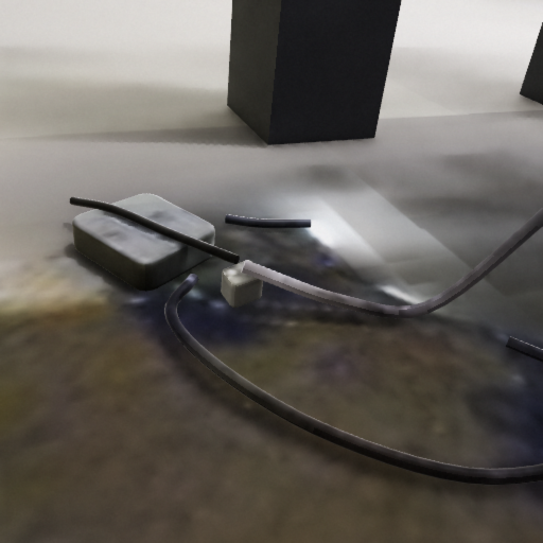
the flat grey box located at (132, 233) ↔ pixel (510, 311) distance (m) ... 0.280
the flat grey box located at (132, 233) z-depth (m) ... 0.417
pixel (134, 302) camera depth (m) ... 0.391
